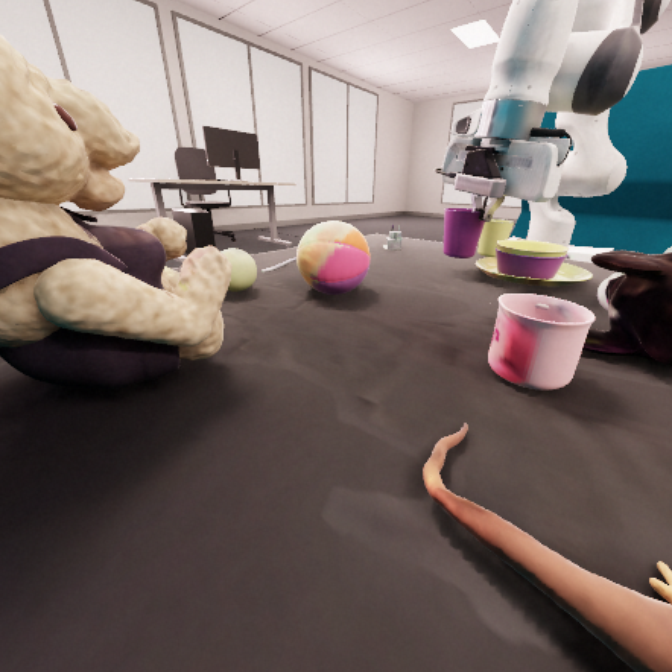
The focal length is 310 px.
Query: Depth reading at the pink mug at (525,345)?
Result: About 22.9 cm
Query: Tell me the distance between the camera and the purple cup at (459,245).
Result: About 52.3 cm
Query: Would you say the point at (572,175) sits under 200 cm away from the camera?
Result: Yes
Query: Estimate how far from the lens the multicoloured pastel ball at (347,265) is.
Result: About 40.6 cm
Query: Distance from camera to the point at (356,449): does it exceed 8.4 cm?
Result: Yes
